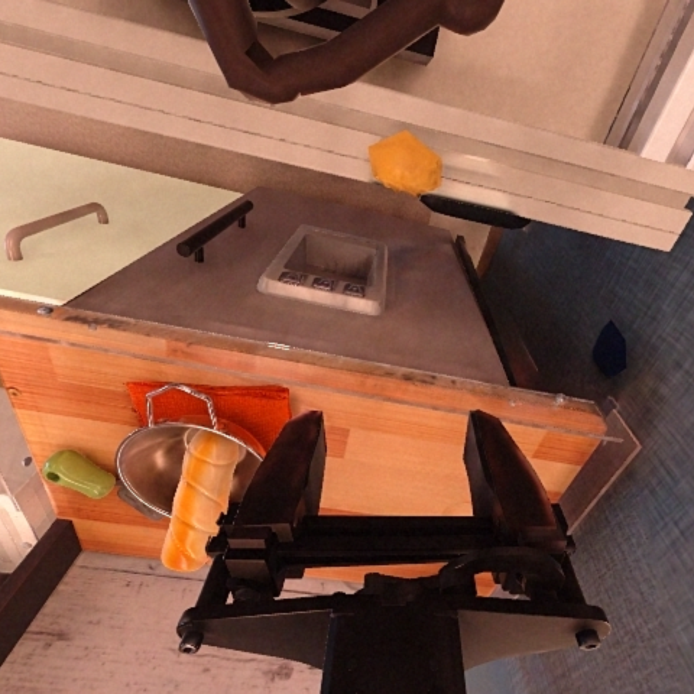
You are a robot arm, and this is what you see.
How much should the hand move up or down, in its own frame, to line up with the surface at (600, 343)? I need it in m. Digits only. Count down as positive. 0.069
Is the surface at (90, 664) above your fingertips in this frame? no
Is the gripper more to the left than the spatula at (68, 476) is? no
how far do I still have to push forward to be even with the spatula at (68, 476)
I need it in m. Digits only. 0.070
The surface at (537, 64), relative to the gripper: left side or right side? right
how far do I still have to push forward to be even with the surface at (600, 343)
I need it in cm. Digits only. 18.0
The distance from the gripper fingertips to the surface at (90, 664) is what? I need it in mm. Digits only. 328
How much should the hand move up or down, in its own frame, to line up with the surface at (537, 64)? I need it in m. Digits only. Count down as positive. -0.123
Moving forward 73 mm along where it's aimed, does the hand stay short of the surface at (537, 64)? yes
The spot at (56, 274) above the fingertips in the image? yes
